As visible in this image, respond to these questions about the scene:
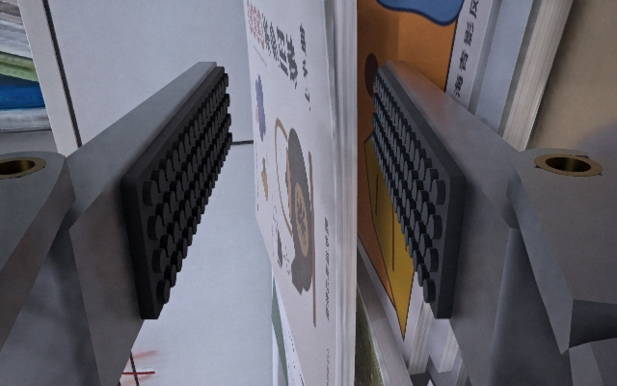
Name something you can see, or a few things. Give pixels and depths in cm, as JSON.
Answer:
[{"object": "white book", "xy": [314, 188], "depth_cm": 17.1}]

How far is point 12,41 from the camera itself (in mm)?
472

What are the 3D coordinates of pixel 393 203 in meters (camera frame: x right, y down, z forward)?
(0.016, 0.002, 0.101)

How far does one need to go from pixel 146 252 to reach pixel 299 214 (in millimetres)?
145

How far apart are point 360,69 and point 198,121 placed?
80 mm

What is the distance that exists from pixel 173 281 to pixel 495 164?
0.149 ft

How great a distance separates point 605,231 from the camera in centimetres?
3.9

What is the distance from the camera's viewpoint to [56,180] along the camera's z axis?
49mm

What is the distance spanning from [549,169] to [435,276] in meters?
0.025

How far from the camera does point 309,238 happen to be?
19.2 centimetres

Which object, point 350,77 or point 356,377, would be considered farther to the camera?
point 356,377

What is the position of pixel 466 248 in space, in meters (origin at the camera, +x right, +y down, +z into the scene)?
(0.019, 0.007, 0.064)

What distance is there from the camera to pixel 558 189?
0.046m

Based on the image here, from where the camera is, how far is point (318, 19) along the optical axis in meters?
0.129

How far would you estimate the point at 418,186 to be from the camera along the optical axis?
0.078 meters

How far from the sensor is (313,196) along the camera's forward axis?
174mm

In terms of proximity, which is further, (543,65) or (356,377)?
(356,377)

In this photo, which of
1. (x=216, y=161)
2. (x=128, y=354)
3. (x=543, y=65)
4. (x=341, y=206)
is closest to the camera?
(x=128, y=354)
